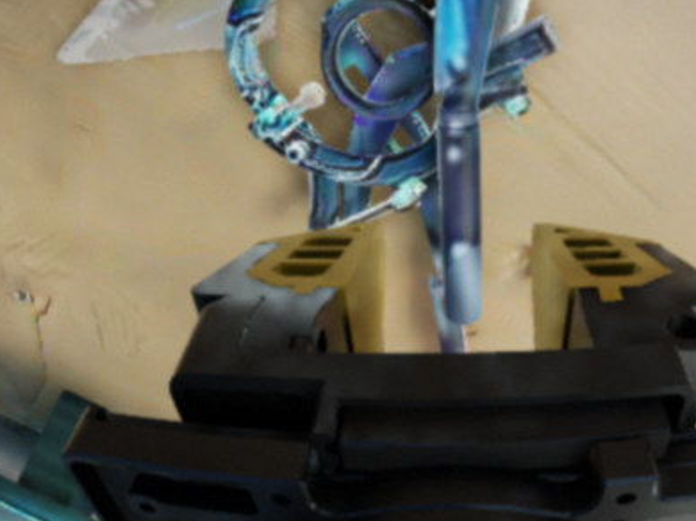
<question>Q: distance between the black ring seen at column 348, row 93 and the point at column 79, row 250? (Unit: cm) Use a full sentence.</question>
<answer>The estimated distance from the point at column 79, row 250 to the black ring seen at column 348, row 93 is 20.4 centimetres.</answer>
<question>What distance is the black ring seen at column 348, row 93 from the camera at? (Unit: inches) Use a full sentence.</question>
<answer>The camera is separated from the black ring seen at column 348, row 93 by 9.1 inches.</answer>
